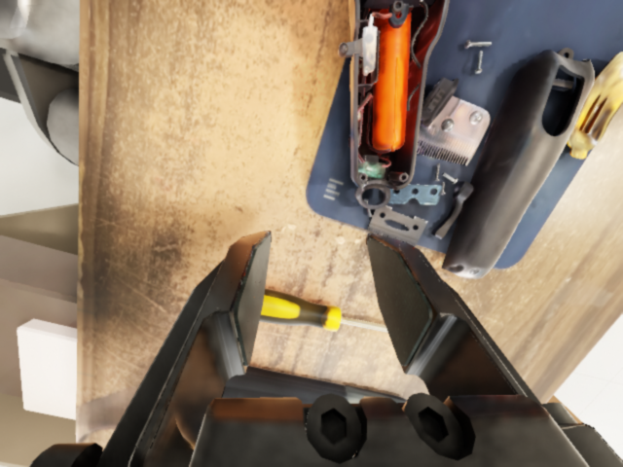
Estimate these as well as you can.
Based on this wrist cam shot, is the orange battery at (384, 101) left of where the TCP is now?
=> No.
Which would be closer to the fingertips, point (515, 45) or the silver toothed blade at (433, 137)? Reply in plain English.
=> Given point (515, 45) and the silver toothed blade at (433, 137), the closer one to the gripper is the silver toothed blade at (433, 137).
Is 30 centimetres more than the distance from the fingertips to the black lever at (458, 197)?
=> Yes.
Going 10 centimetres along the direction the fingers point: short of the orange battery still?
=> No.
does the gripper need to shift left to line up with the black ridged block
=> No.
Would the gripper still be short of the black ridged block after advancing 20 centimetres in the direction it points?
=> No.
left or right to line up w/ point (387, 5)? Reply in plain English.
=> To reach point (387, 5), the hand has to go right.
